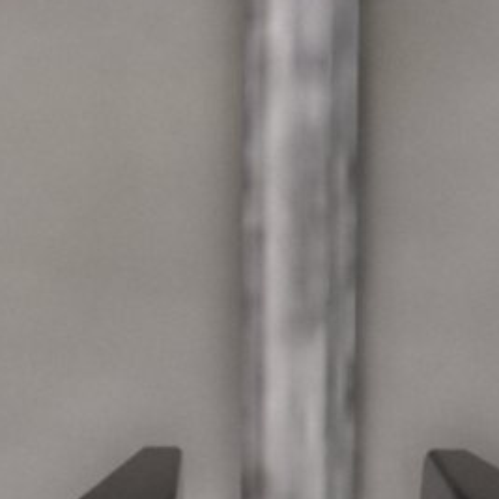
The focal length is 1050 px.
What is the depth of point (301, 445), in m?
0.11
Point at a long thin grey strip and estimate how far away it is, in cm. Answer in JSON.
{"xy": [318, 49], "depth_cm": 11.1}
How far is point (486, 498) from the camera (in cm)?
9.0
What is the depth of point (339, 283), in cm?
11.6
